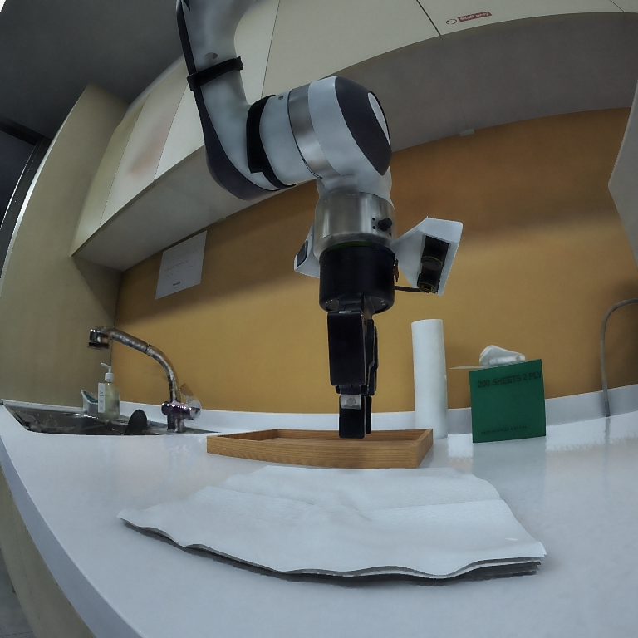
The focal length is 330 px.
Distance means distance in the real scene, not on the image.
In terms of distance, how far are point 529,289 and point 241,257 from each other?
798 mm

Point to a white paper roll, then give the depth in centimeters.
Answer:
(428,344), 55.8 centimeters

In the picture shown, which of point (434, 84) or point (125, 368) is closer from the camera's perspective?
point (434, 84)

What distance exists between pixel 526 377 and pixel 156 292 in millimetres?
1280

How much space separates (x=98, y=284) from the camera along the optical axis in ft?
4.374

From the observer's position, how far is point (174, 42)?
114.6 centimetres

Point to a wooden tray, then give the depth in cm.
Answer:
[341, 452], 34.7 cm

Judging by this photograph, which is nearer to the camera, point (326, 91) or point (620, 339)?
point (326, 91)

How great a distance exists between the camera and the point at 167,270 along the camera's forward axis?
1214 millimetres

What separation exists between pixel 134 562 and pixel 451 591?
0.435 ft

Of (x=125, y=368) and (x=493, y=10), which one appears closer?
(x=493, y=10)

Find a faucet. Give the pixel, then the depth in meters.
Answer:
[174,406], 0.799 meters

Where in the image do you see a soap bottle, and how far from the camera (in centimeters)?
(110, 409), 97.8 centimeters

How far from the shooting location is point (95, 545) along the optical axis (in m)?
0.106

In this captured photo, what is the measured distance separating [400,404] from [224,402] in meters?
0.514

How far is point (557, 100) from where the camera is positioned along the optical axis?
19.97 inches

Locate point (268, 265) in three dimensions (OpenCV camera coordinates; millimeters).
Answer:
(-143, -152, 918)

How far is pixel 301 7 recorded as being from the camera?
685mm

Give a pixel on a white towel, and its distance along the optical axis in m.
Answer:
(239,526), 0.152 m

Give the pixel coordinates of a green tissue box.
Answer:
(508,402)

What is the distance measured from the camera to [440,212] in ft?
2.236

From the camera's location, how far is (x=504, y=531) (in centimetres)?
11.6

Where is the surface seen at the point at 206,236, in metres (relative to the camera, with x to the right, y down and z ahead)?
(-0.408, -0.299, 1.117)
